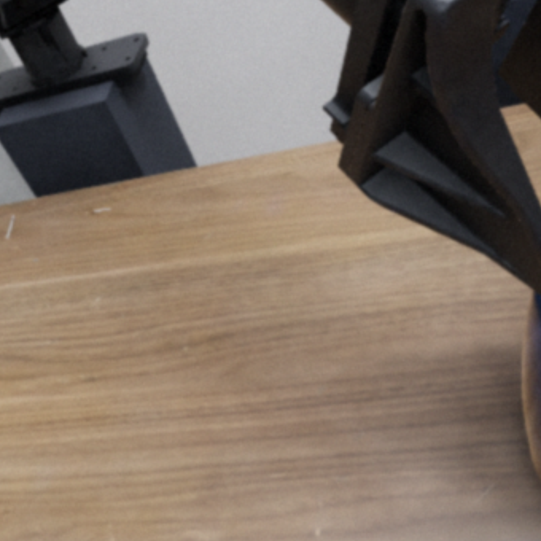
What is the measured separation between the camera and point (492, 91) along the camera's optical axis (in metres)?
0.207

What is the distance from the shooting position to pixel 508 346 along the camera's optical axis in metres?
0.376

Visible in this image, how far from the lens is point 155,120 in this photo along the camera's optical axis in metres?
0.833

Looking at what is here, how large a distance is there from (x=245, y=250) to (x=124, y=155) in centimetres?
33.0

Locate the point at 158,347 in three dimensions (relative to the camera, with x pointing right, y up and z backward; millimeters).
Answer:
(-70, -48, -448)

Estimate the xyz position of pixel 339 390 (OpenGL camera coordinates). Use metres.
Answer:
(0.036, -0.063, -0.387)

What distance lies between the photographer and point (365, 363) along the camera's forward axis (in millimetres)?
394

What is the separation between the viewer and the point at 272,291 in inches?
17.81

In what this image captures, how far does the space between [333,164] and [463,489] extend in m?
0.262

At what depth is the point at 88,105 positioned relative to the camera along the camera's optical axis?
0.724m

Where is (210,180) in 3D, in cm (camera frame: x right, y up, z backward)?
(-4.6, 7.0, -55.8)

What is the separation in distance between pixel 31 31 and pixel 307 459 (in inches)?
21.84

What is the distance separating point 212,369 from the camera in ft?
1.386

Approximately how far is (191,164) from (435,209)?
2.277 feet

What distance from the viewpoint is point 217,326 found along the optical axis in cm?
44.6

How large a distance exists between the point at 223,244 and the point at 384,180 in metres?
0.246

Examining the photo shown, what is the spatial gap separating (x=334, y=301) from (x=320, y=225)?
0.070m

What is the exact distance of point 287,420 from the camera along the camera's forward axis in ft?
1.257
